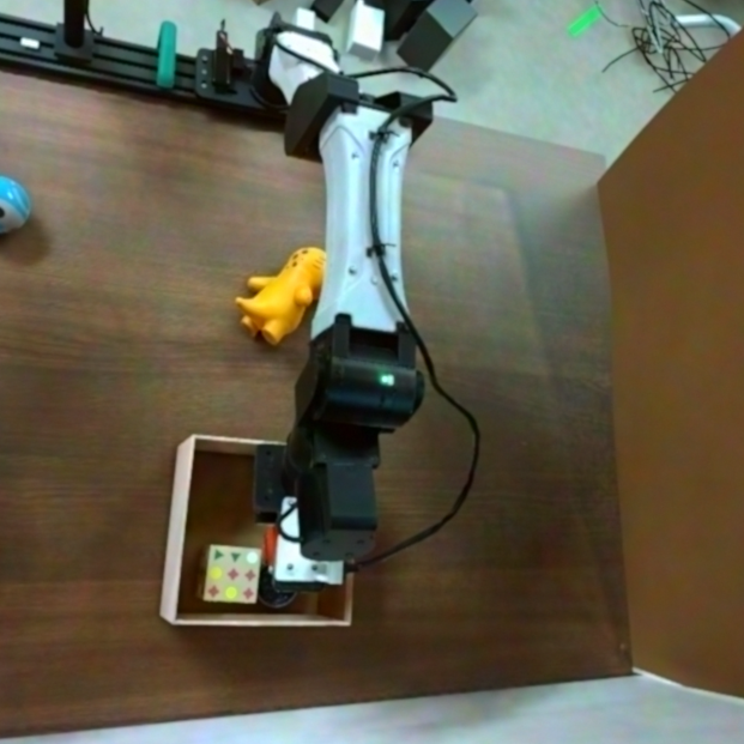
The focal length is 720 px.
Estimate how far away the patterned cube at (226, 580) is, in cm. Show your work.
Actual size ≈ 5.6 cm
Opposite edges: (225, 601), (230, 546)
Apparent size = sqrt((230 - 225)^2 + (601 - 546)^2) = 55 px
Depth = focal length * actual size / apparent size = 720 * 5.6 / 55 = 73.3 cm
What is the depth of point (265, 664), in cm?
81.9
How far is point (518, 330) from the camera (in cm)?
105.3
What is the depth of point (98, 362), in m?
0.820
